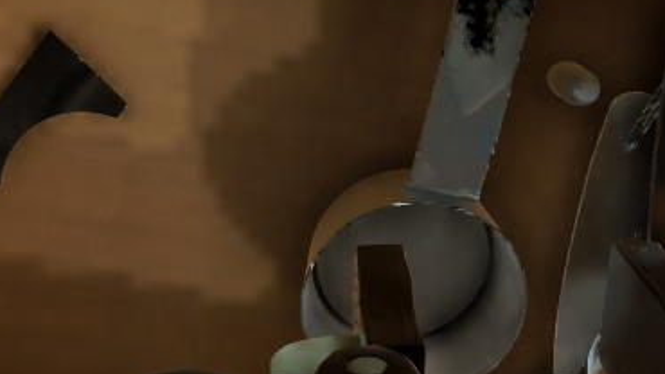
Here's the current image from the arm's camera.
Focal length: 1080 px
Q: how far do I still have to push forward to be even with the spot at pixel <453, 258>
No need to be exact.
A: approximately 5 inches
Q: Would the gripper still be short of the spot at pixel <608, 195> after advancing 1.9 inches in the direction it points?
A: yes
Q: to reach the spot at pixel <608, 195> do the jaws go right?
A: yes
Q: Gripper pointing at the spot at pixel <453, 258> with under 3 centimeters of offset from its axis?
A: no
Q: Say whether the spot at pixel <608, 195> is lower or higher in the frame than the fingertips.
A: higher
